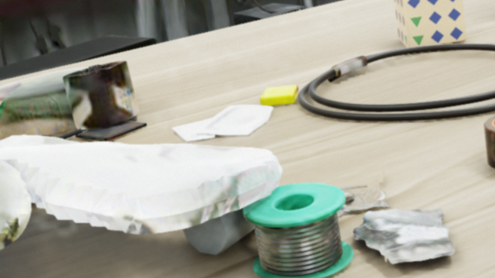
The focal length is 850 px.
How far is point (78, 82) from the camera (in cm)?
69.5
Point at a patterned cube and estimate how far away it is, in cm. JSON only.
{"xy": [439, 5], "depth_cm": 81.4}
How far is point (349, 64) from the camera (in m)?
0.751
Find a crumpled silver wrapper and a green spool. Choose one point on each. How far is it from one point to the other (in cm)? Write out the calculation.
Crumpled silver wrapper: pixel (421, 244), depth ≈ 39.7 cm
Green spool: pixel (289, 243), depth ≈ 39.2 cm
Difference across the image ≈ 6.1 cm
Depth difference = 39.7 - 39.2 = 0.5 cm
Distance = √(difference across the image² + depth difference²) = √(6.1² + 0.5²) = 6.1 cm
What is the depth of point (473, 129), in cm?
56.9
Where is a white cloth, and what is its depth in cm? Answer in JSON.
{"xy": [94, 188], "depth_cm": 38.3}
